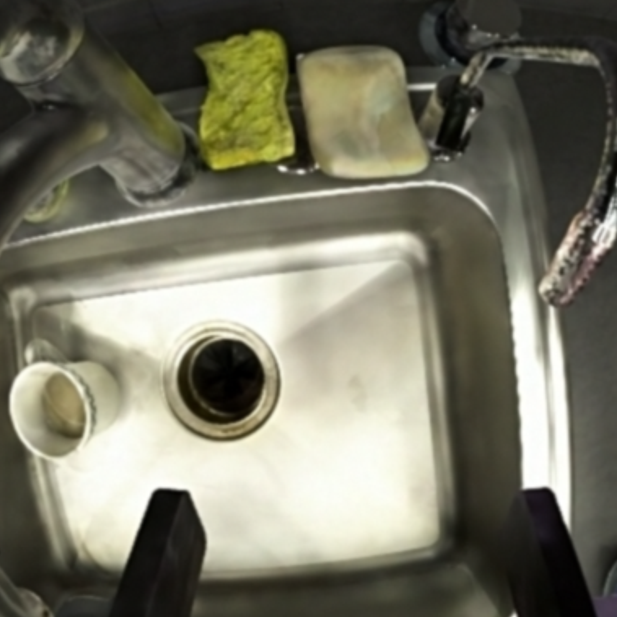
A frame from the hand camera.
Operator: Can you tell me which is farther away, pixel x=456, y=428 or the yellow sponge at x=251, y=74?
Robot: Pixel x=456, y=428
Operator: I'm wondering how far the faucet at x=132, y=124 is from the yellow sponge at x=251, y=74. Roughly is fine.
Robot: 11 centimetres
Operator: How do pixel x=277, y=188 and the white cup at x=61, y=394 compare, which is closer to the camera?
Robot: Pixel x=277, y=188
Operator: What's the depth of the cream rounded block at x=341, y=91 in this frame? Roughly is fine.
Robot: 28 centimetres
